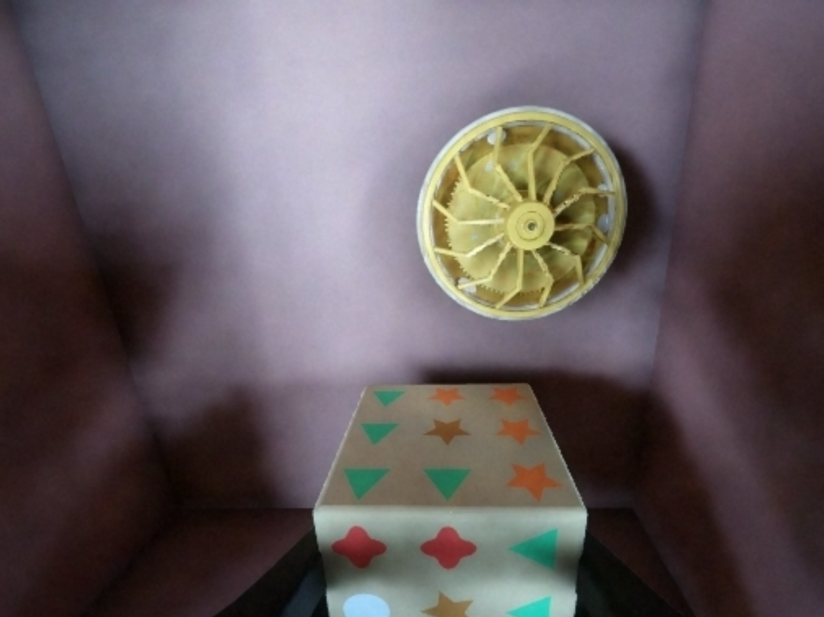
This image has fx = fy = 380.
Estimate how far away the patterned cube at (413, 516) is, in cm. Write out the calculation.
Real size ≈ 4.8 cm
Edge pixels: (313, 516), (586, 516)
Size in pixels = 586 − 313 = 273 px
Depth = focal length × real size ÷ size in pixels = 380 × 4.8 ÷ 273 = 6.7 cm
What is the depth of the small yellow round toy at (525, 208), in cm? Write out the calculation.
Real size ≈ 4.9 cm
Edge pixels: (444, 290), (599, 135)
Size in pixels = √((599 − 444)² + (290 − 135)²) = 219 px
Depth = focal length × real size ÷ size in pixels = 380 × 4.9 ÷ 219 = 8.5 cm
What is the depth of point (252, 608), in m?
0.057
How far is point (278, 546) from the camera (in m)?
0.139
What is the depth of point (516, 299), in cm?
10.2
